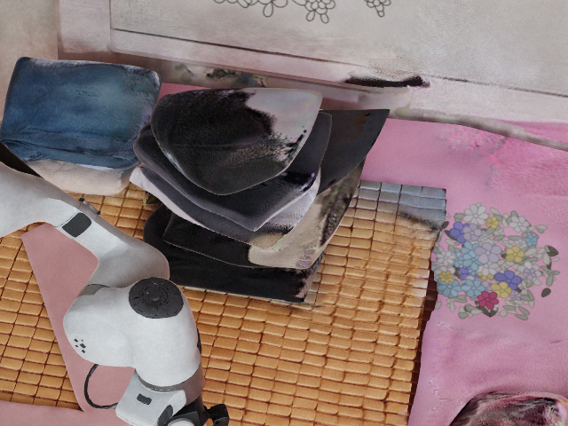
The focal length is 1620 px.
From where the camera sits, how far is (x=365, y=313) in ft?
8.805

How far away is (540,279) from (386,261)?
10.37 inches

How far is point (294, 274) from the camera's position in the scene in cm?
266.3

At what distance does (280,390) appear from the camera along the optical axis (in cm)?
257.3

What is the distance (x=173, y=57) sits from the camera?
2972 millimetres

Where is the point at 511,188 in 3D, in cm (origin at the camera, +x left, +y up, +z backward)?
(-40.2, 4.3, -285.6)

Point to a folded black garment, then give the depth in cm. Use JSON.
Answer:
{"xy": [220, 142], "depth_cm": 257.1}

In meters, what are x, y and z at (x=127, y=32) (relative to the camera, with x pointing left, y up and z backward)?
(0.286, 0.330, -2.953)

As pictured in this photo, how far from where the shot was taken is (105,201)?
282.1 centimetres

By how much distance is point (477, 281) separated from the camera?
8.988 ft

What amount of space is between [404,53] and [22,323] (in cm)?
82.5

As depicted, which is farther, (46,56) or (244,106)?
(46,56)

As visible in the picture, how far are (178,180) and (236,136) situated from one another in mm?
119

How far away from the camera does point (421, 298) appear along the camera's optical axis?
8.881 feet

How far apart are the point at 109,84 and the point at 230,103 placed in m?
0.351

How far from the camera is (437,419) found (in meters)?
2.546

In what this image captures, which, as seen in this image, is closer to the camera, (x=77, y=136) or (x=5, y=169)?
(x=5, y=169)

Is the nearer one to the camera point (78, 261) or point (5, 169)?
point (5, 169)
